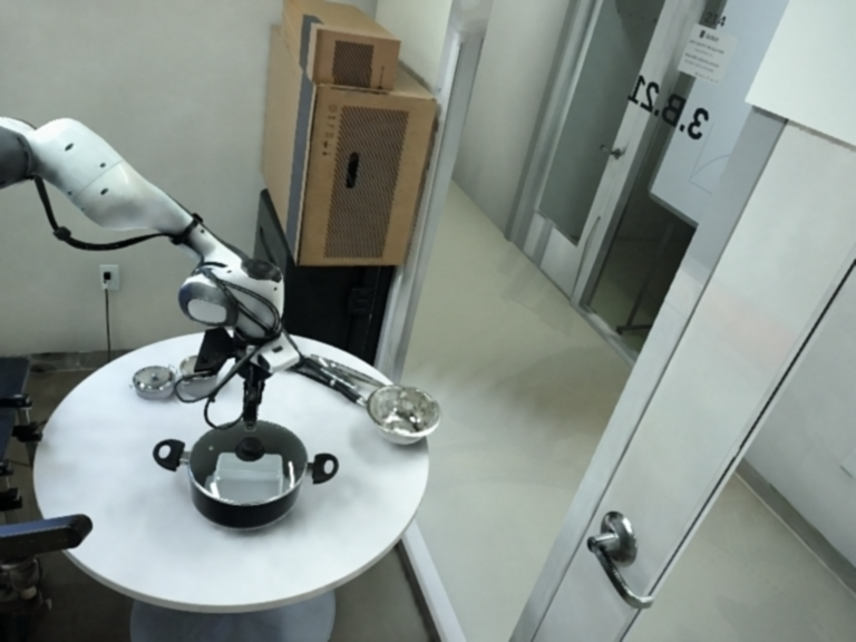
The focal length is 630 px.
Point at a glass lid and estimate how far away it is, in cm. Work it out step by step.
Location: (225, 460)
Edges: (188, 462), (307, 462)
Apparent size = 307 - 188 = 119 px
True size: about 24.3 cm
Distance from the camera = focal length * true size / apparent size = 630 * 24.3 / 119 = 128.6 cm
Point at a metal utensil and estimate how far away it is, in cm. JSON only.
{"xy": [373, 383], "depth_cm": 181.8}
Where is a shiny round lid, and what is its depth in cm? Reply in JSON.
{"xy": [161, 379], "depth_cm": 160.0}
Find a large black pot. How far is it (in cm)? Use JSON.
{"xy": [279, 509], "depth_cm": 131.8}
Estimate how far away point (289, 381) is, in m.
1.76
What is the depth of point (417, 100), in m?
1.76
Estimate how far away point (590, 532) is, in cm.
124.2
